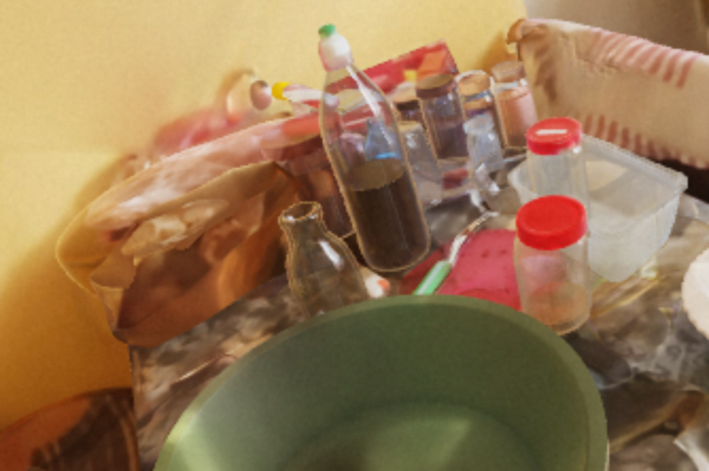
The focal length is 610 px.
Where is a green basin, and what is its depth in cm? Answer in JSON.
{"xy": [491, 425], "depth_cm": 41.9}
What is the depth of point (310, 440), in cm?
46.9
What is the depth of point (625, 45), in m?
0.744
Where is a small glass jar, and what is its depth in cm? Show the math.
Pixel: (325, 278)
Edge pixels: (286, 267), (348, 247)
Span in pixels = sqrt((348 - 286)^2 + (267 - 247)^2) = 65 px
Real span: about 5.9 cm
Distance = focal length * real span / span in pixels = 610 * 5.9 / 65 = 55.4 cm
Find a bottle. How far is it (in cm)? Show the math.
Pixel: (368, 164)
Edge pixels: (339, 70), (405, 267)
Span in pixels = sqrt((405 - 339)^2 + (267 - 70)^2) = 208 px
Real span: about 22.0 cm
Distance = focal length * real span / span in pixels = 610 * 22.0 / 208 = 64.5 cm
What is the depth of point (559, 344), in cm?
36.0
